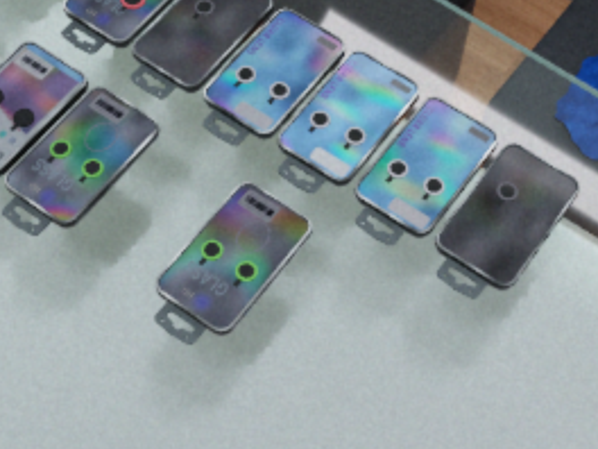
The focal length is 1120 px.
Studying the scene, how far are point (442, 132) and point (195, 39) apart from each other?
17.4 centimetres

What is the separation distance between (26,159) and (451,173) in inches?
10.40

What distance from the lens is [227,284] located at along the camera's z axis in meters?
0.658

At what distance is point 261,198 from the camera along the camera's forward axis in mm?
687

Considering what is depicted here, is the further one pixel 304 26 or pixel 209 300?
pixel 304 26

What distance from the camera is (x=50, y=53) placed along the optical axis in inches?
28.92

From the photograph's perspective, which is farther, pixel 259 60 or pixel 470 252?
pixel 259 60

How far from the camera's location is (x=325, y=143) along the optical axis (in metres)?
0.706

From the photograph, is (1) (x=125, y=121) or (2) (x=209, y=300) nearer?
(2) (x=209, y=300)

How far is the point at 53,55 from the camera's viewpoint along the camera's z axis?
0.734 metres

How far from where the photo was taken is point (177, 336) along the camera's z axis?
0.647 m

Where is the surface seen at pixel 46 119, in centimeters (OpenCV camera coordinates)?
(-15.9, -6.6, 71.2)

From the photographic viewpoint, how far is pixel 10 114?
713 millimetres

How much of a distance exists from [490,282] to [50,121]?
292 millimetres

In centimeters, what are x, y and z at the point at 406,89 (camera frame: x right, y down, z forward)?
(7.0, -8.7, 72.7)

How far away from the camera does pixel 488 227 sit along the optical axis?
67.9cm

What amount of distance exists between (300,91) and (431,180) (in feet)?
0.344

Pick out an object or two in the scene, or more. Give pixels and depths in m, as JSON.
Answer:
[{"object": "packet", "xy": [207, 293], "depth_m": 0.656}]
